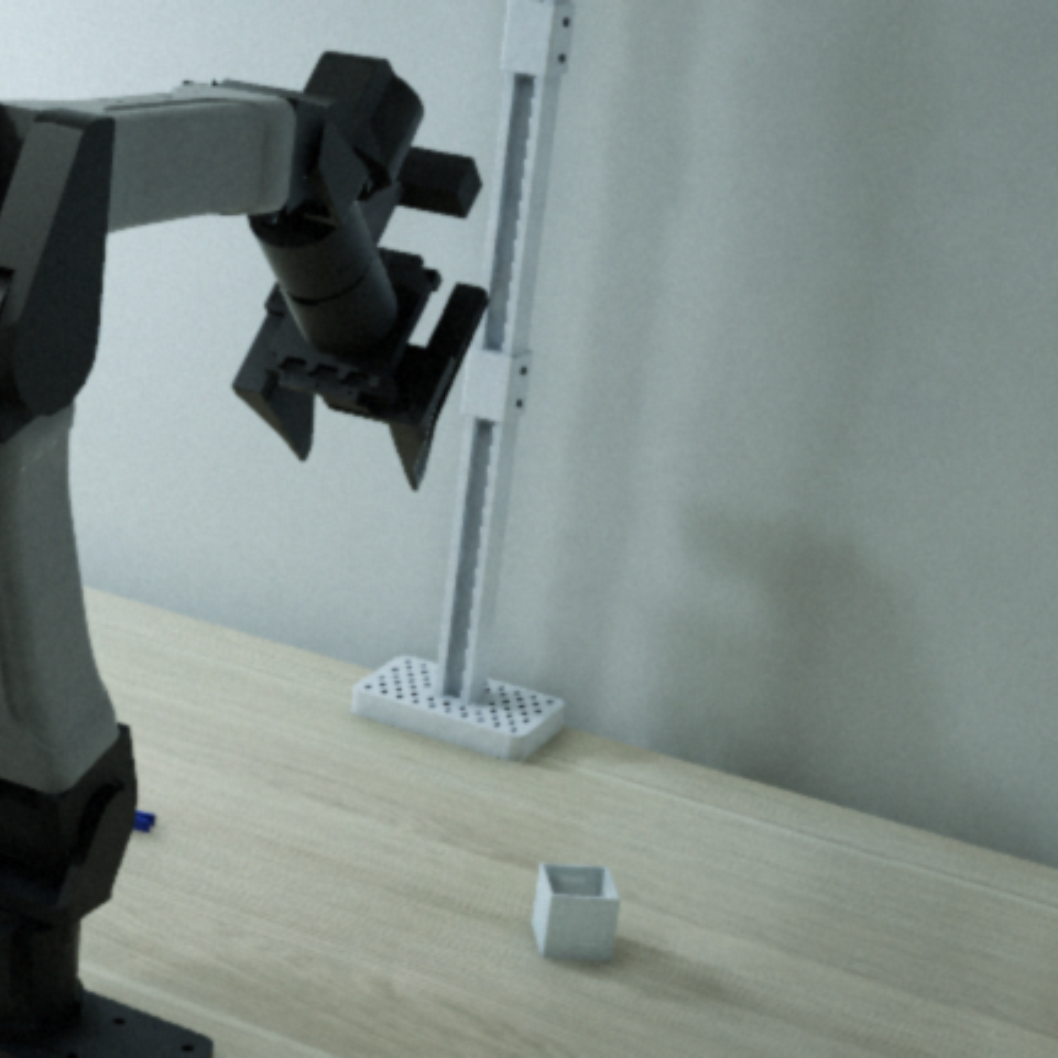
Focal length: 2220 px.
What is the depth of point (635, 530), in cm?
150.4
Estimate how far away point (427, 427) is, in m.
1.278
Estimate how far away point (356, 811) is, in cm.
137.4
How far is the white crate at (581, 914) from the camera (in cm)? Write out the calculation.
Real size ≈ 5.5 cm
Edges: (573, 959), (578, 864)
Apparent size = √((578 − 573)² + (959 − 864)²) = 95 px
Distance = focal length × real size / apparent size = 2220 × 5.5 / 95 = 128.5 cm
